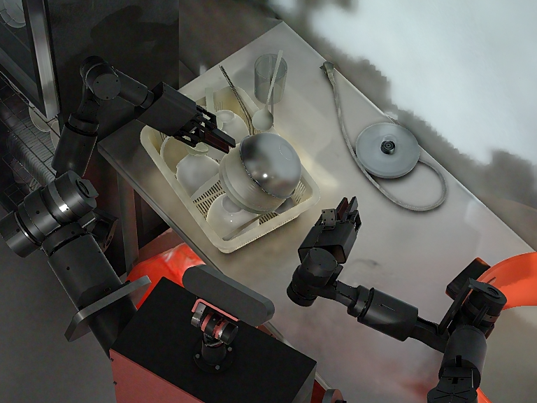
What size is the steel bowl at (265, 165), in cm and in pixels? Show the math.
Physical span ~ 16.3 cm
Opposite edges: (245, 136), (296, 186)
Span in pixels = sqrt((296 - 245)**2 + (186 - 136)**2) = 71 px
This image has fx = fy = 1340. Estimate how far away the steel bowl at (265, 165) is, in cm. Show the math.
Distance from the camera = focal length * physical span / span in pixels = 1340 * 16.3 / 71 = 307.6 cm
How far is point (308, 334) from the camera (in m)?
2.946
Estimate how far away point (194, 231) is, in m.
3.070
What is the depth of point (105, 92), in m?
2.667
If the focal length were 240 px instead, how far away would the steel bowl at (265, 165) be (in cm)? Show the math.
Distance from the camera = focal length * physical span / span in pixels = 240 * 16.3 / 71 = 55.1 cm
